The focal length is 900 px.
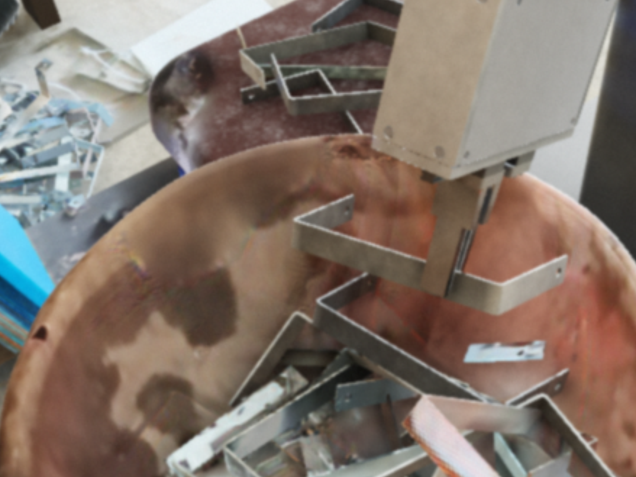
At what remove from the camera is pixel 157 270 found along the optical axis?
618mm

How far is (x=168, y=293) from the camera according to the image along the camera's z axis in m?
0.625

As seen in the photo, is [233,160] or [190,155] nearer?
[233,160]

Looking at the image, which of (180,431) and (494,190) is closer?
(494,190)

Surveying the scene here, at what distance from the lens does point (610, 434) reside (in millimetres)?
534

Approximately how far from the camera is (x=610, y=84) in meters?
1.007

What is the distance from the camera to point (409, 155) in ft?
1.335

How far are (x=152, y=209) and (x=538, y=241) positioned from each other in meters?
0.257

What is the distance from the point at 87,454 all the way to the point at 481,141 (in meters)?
0.320

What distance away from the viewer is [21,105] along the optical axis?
140.6 centimetres

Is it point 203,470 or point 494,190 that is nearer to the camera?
point 494,190

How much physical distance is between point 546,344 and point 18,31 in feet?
4.528

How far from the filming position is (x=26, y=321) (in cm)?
109.4

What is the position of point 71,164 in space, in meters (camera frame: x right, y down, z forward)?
(-0.364, -0.109, 1.329)

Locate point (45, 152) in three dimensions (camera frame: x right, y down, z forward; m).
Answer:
(-0.408, -0.128, 1.346)

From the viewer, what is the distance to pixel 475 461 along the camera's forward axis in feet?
1.285

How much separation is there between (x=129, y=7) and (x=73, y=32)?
11.9cm
